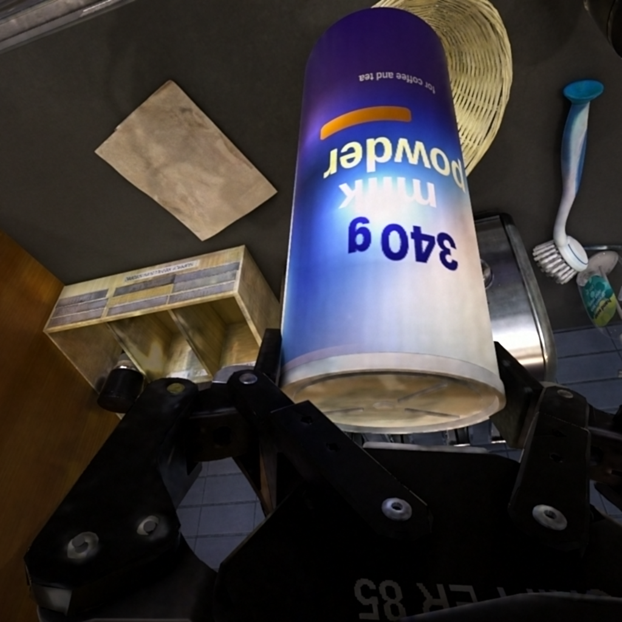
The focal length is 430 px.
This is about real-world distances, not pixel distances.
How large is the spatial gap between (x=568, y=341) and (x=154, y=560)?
30.57 inches

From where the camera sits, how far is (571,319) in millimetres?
692

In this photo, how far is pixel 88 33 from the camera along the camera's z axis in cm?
37.5

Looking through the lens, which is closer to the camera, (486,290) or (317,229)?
(317,229)

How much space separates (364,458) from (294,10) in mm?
394

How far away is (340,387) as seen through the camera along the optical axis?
13.1 cm

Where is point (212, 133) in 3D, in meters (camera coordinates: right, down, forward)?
(-0.102, -0.183, 0.442)

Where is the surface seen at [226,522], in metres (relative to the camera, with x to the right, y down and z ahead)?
(-0.136, 0.343, 0.691)

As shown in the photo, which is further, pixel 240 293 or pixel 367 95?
pixel 240 293

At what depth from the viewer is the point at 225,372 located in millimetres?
130

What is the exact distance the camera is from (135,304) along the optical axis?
0.562m

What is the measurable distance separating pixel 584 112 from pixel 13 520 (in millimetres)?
754

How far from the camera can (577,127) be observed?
409mm

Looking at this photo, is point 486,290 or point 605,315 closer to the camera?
point 486,290

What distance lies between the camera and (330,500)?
0.077 meters

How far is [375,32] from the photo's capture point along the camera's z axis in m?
0.188

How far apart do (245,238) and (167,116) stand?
177 mm
